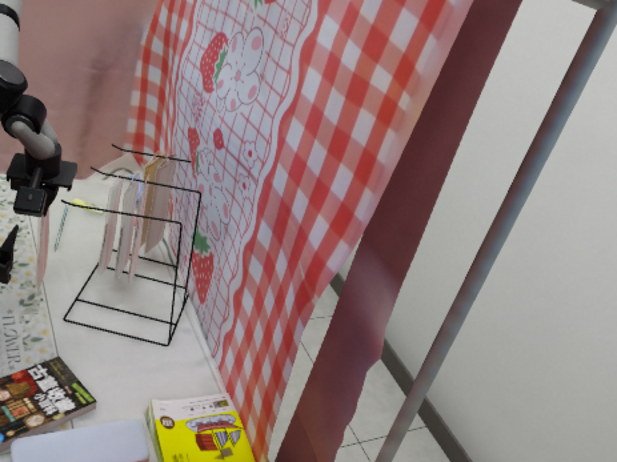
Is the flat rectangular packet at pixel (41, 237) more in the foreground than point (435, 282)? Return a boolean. True
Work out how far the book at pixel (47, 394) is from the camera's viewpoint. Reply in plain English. In this image, the depth of the book at pixel (47, 394) is roughly 3.7 feet.
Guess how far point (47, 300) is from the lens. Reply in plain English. Point (47, 300) appears at a camera distance of 4.4 feet.
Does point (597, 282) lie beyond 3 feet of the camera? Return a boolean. True
